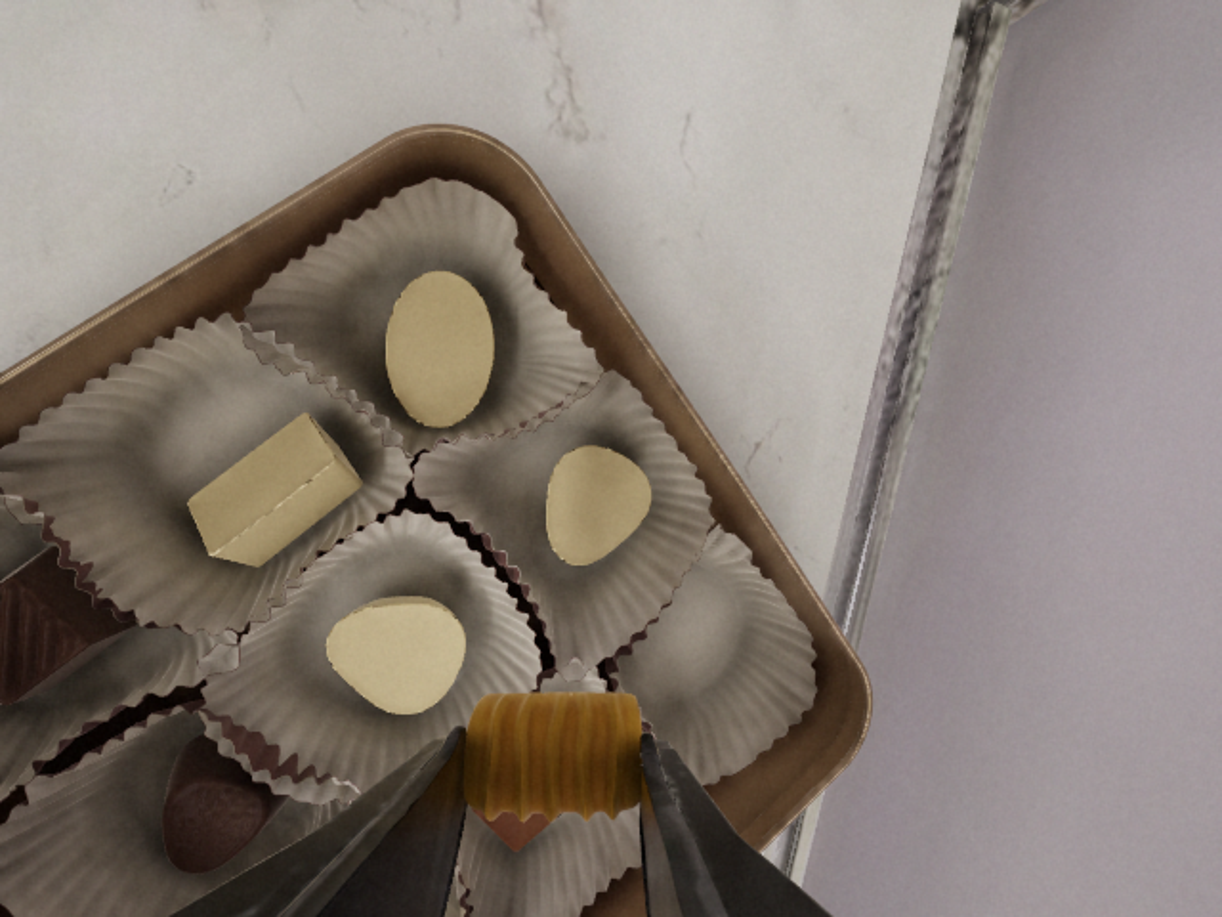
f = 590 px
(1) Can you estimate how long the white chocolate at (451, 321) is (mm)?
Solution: 41
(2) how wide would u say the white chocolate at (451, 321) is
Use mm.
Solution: 28
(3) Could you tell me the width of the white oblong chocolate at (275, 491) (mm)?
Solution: 24
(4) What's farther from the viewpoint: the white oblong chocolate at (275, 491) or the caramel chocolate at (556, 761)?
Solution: white oblong chocolate
